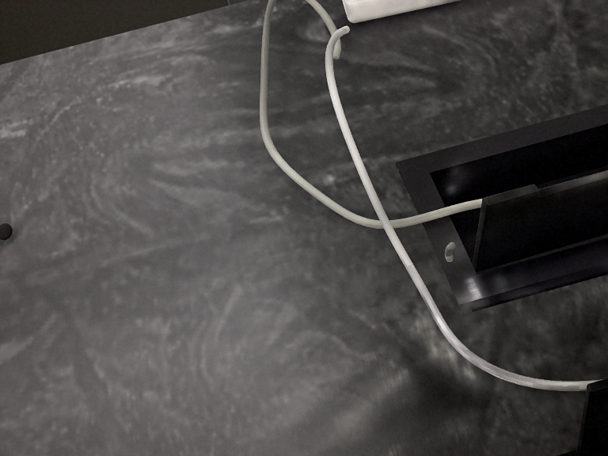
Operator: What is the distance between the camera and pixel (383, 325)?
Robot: About 32.1 in from the camera.
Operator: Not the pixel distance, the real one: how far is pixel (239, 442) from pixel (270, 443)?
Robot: 0.6 in
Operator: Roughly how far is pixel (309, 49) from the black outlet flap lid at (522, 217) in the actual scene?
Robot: Around 10.9 in.
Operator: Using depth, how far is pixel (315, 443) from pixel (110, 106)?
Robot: It comes to 12.8 in.
